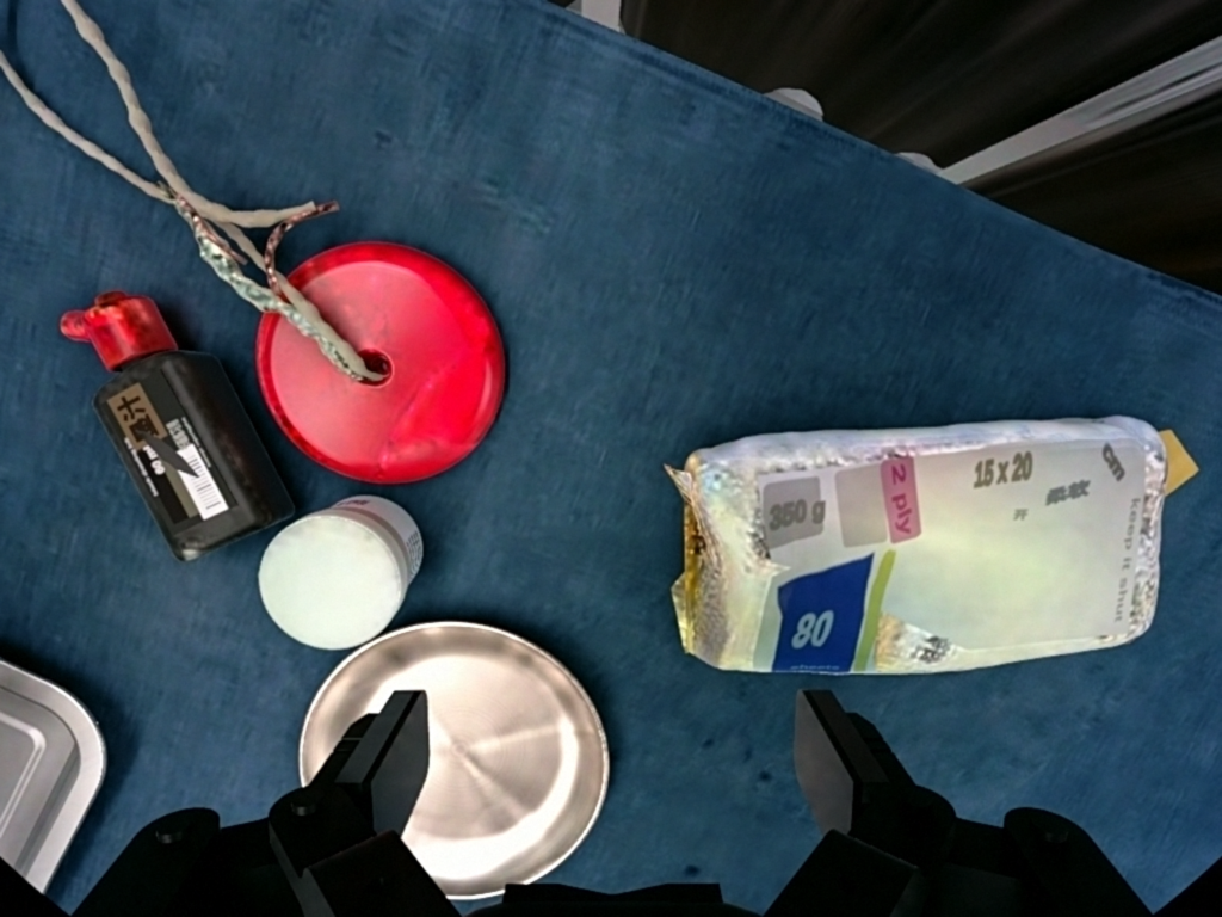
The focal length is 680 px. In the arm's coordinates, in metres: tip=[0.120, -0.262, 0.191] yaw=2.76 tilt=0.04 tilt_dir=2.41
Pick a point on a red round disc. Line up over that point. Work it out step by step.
Red round disc: at (376, 289)
Going straight down, the gripper lands at: (599, 541)
Error right in the picture ≈ -0.088 m
Error up in the picture ≈ 0.108 m
Picture right, in the arm's axes = (cos(yaw), sin(yaw)) = (cos(2.76), sin(2.76)) = (-0.928, 0.372)
Picture up, in the arm's axes = (-sin(yaw), cos(yaw)) = (-0.372, -0.928)
Move = error right · picture right + error up · picture up = -0.088 · (-0.928, 0.372) + 0.108 · (-0.372, -0.928) = (0.041, -0.133) m
Goal = tip + move = (0.120, -0.262) + (0.041, -0.133) = (0.161, -0.395) m
Distance to move = √(0.041² + (-0.133)²) = 0.139 m
Lined up to begin with (within 0.02 m)? 0.139 ≥ 0.02, so no
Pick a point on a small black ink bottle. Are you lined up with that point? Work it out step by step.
Small black ink bottle: at (181, 412)
Going straight down, the gripper lands at: (599, 541)
Error right in the picture ≈ -0.157 m
Error up in the picture ≈ 0.062 m
Picture right, in the arm's axes = (cos(yaw), sin(yaw)) = (cos(2.76), sin(2.76)) = (-0.928, 0.372)
Picture up, in the arm's axes = (-sin(yaw), cos(yaw)) = (-0.372, -0.928)
Move = error right · picture right + error up · picture up = -0.157 · (-0.928, 0.372) + 0.062 · (-0.372, -0.928) = (0.123, -0.116) m
Goal = tip + move = (0.120, -0.262) + (0.123, -0.116) = (0.243, -0.378) m
Distance to move = √(0.123² + (-0.116)²) = 0.169 m
Lined up (within 0.02 m)? 0.169 ≥ 0.02, so no
